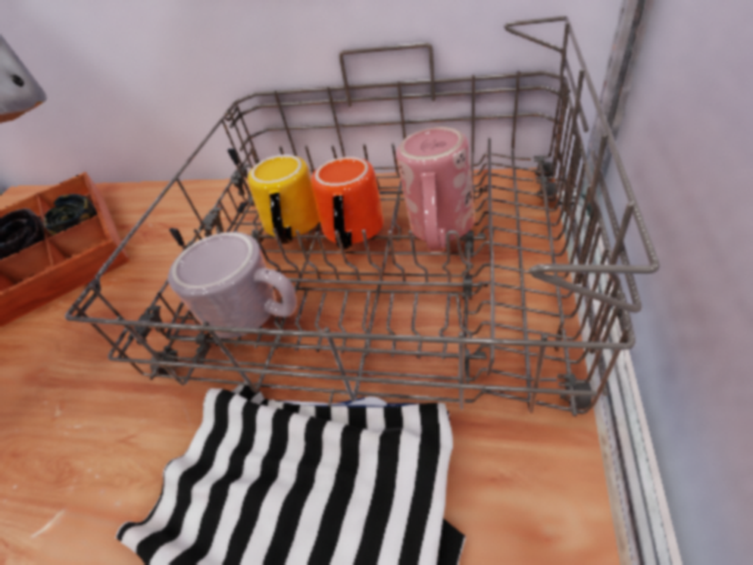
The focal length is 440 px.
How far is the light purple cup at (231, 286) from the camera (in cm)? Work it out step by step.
Real size ~ 12.2 cm
Edges: (194, 242), (263, 323)
Size in the image = sqrt((263 - 194)**2 + (323 - 242)**2) = 106 px
Depth = focal length * real size / size in the image = 440 * 12.2 / 106 = 50.6 cm
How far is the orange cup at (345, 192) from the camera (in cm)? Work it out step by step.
Real size ~ 11.6 cm
Edges: (338, 157), (357, 242)
Size in the image = sqrt((357 - 338)**2 + (242 - 157)**2) = 87 px
Depth = focal length * real size / size in the image = 440 * 11.6 / 87 = 58.7 cm
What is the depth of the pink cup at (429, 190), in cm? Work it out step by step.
Real size ~ 8.3 cm
Edges: (404, 196), (472, 182)
Size in the image = sqrt((472 - 404)**2 + (196 - 182)**2) = 69 px
Depth = focal length * real size / size in the image = 440 * 8.3 / 69 = 52.9 cm
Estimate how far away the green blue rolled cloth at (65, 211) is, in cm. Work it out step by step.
Real size ~ 7.6 cm
Edges: (44, 222), (88, 200)
Size in the image = sqrt((88 - 44)**2 + (222 - 200)**2) = 49 px
Depth = focal length * real size / size in the image = 440 * 7.6 / 49 = 68.2 cm
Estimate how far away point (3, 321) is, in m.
0.656
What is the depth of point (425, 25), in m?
0.597
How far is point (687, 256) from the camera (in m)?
0.416
